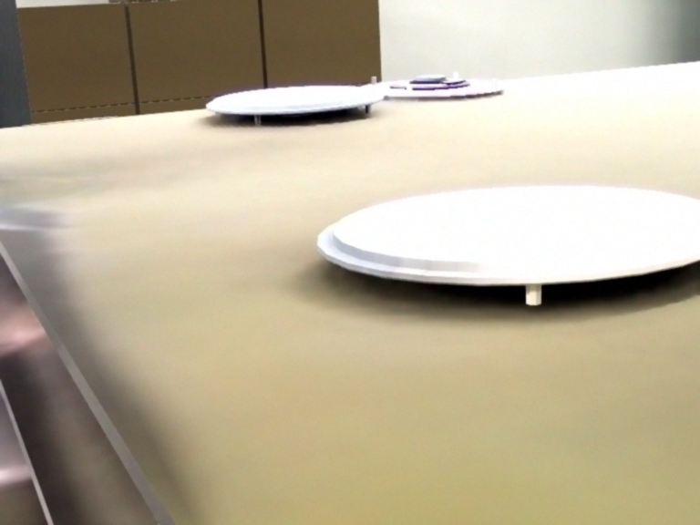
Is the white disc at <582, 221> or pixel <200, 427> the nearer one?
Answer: Pixel <200, 427>.
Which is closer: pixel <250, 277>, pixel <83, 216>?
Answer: Pixel <250, 277>.
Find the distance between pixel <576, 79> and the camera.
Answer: Approximately 58.5 cm.
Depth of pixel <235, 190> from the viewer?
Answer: Approximately 30.5 cm.
